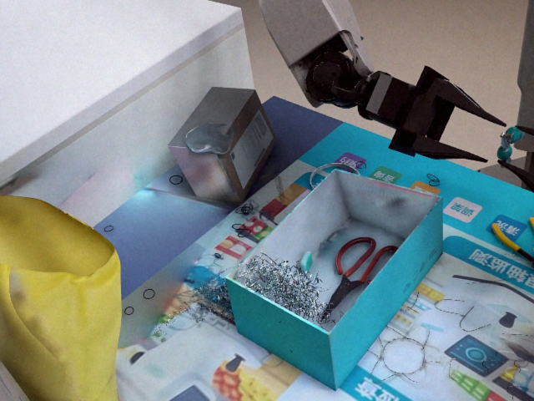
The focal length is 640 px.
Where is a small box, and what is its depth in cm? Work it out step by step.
Pixel: (254, 143)
Endpoints: (192, 189), (260, 100)
Apparent span = sqrt((260 - 192)^2 + (189 - 100)^2) = 112 px
Actual span: about 19.8 cm
Distance = focal length * actual span / apparent span = 640 * 19.8 / 112 = 113.1 cm
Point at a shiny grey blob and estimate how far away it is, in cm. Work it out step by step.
Pixel: (207, 131)
Endpoints: (185, 139), (232, 139)
Apparent span = 232 - 185 = 47 px
Actual span: about 7.5 cm
Distance = focal length * actual span / apparent span = 640 * 7.5 / 47 = 102.1 cm
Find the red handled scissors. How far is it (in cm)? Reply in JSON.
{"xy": [336, 296], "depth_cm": 87.2}
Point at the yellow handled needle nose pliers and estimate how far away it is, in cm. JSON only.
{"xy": [515, 248], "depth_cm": 90.4}
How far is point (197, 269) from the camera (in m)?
0.965
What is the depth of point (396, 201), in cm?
91.1
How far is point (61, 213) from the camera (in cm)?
79.8
